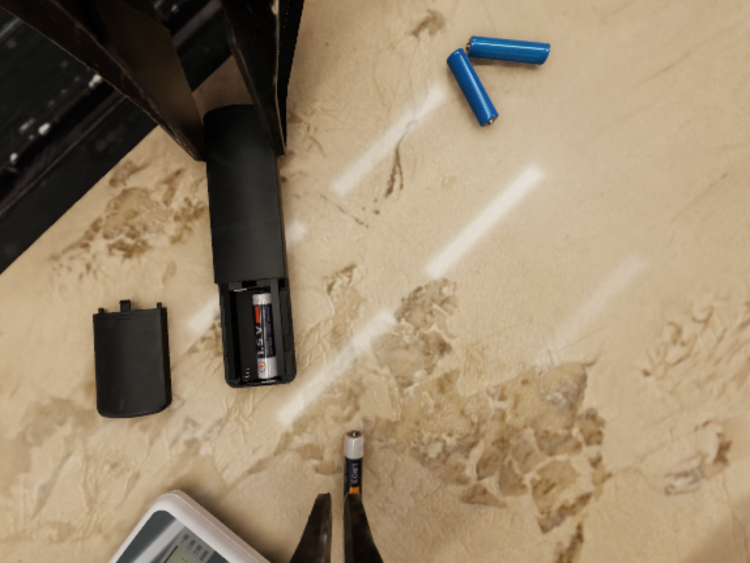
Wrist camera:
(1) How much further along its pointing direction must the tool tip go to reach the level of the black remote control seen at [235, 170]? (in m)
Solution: 0.04 meters or so.
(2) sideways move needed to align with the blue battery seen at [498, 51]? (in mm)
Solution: About 86 millimeters to the right.
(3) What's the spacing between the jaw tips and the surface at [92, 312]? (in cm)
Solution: 17 centimeters away.
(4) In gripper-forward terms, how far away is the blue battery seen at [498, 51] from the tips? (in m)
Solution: About 0.04 meters, forward only.
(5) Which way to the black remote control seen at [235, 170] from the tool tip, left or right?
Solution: From what I can see, left.
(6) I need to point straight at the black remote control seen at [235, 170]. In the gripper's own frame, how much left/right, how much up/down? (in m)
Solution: Shift 0.06 meters to the left and 0.15 meters up.
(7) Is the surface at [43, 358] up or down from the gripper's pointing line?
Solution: For pointing at the surface at [43, 358], the required vertical shift in the gripper's own frame is up.
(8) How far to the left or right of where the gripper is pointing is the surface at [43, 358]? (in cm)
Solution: Looks like 17 centimeters to the left.
